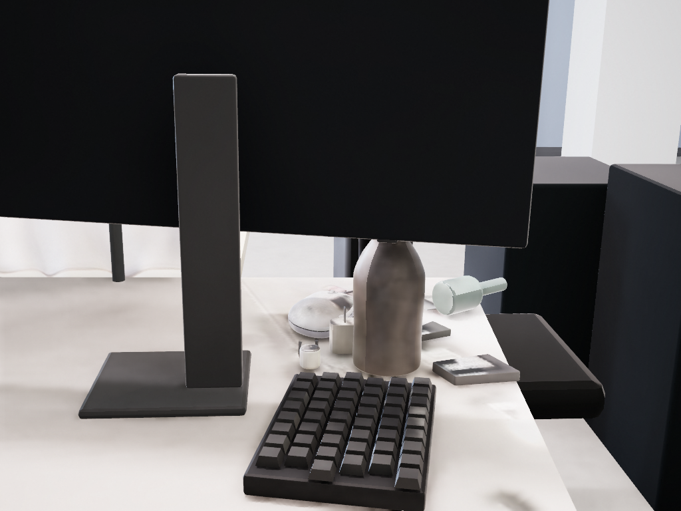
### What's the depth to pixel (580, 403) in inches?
54.8in

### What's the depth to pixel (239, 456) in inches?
24.5in

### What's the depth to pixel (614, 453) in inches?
82.3in

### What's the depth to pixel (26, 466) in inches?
23.8in

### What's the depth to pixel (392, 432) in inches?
24.0in

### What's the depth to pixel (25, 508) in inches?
21.8in

